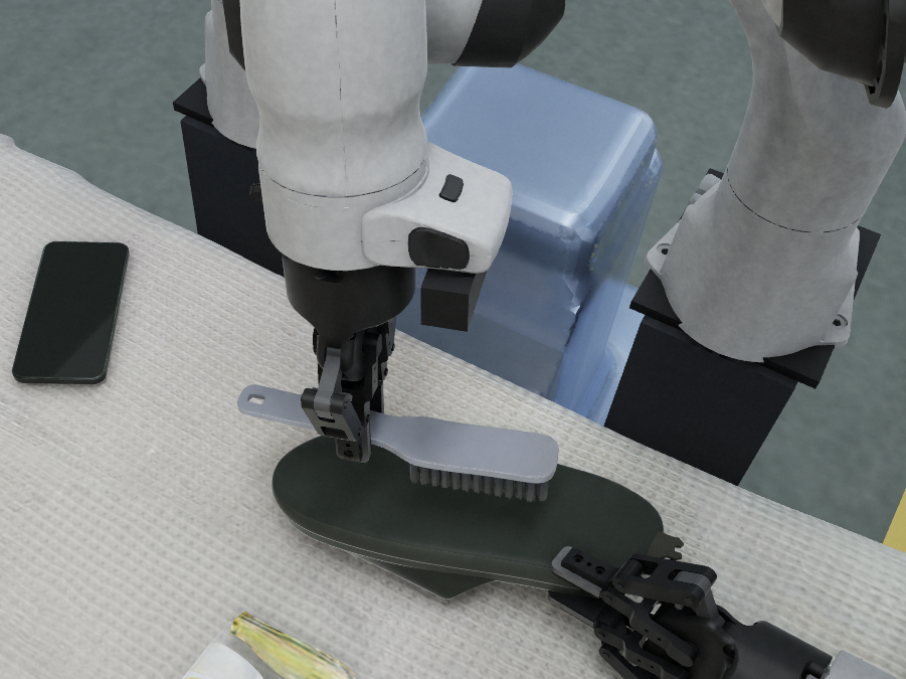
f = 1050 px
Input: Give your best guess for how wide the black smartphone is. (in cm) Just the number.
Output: 7.8
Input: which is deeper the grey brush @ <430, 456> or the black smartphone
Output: black smartphone
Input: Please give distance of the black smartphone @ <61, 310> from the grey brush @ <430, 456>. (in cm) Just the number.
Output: 39.4
